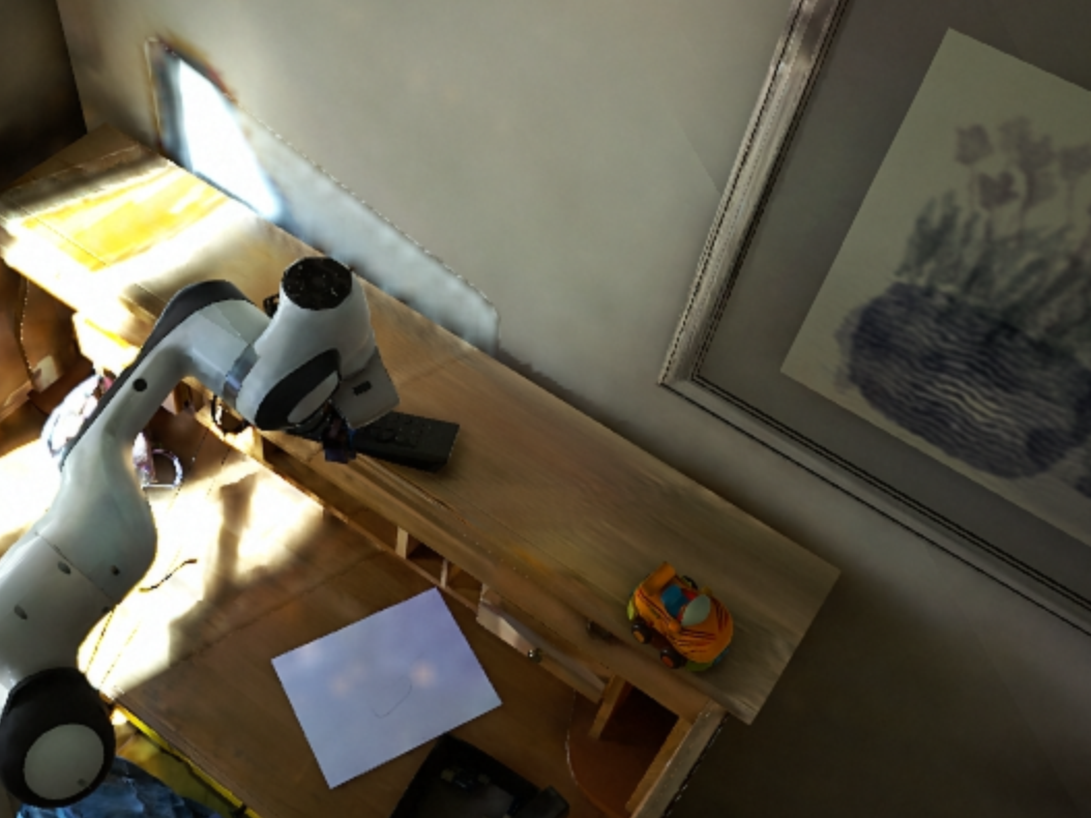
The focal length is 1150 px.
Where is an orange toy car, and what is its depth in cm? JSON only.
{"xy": [694, 624], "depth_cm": 128.7}
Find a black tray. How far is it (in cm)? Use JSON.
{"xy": [446, 808], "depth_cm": 161.3}
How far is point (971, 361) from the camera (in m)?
1.128
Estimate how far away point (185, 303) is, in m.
1.145
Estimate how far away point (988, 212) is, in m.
1.014
